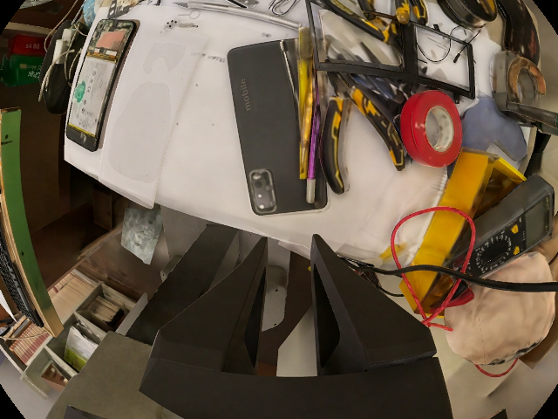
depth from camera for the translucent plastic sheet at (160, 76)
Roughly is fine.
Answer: 17 centimetres
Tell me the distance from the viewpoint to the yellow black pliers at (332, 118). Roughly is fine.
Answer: 18 centimetres
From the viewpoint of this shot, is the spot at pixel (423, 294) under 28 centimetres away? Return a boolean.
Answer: True
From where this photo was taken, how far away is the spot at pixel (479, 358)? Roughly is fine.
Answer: 14 centimetres
